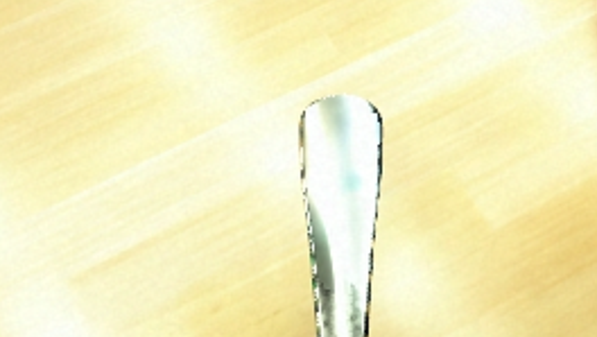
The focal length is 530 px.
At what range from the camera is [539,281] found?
169 millimetres

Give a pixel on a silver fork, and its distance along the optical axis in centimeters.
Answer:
[333, 173], 12.5 centimeters

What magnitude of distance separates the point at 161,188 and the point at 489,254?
11.4cm

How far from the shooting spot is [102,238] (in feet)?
0.60

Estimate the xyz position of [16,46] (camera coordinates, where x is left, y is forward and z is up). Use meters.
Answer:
(0.108, 0.214, 0.046)

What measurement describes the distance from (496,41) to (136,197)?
0.14 metres

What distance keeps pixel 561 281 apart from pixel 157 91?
6.16 inches

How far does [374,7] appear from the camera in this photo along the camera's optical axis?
21.0 centimetres

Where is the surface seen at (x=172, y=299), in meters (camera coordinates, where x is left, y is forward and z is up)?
(0.040, 0.175, -0.043)

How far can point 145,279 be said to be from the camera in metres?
0.18

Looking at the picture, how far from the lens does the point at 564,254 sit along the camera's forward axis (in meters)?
0.17

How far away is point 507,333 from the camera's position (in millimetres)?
164

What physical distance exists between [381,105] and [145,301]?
10.6cm

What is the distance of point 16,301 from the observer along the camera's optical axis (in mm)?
179

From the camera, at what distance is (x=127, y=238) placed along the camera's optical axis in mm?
184
